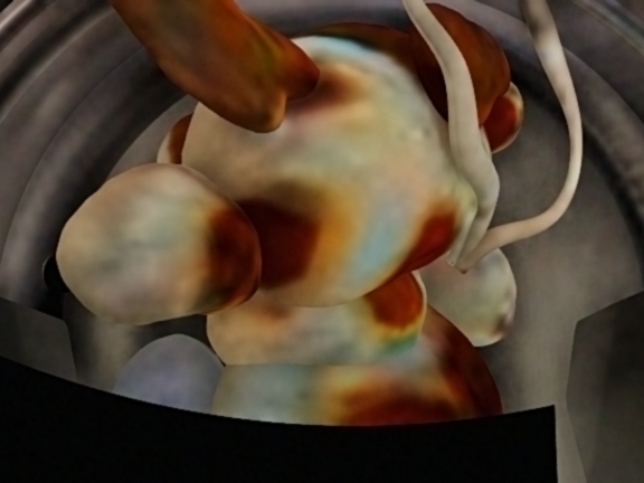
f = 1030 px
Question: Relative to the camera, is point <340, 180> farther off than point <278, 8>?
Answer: no

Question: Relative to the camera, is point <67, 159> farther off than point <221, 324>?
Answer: yes

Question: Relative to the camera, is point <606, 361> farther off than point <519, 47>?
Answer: no

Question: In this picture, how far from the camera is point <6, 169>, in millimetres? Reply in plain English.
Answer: It's 116 mm away.

